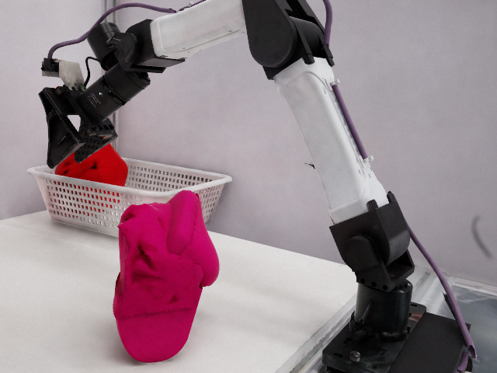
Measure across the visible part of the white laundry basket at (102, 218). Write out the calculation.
Real size ≈ 35.5 cm
Opposite edges: (45, 204), (223, 187)
Apparent size = √((223 - 45)² + (204 - 187)²) = 179 px
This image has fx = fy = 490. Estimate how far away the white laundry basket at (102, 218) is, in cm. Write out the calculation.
Distance = focal length × real size / apparent size = 490 × 35.5 / 179 = 97.2 cm
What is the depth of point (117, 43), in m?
0.770
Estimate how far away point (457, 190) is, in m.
0.825
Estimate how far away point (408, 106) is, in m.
0.846
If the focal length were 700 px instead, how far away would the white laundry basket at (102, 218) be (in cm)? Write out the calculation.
Distance = focal length × real size / apparent size = 700 × 35.5 / 179 = 138.8 cm
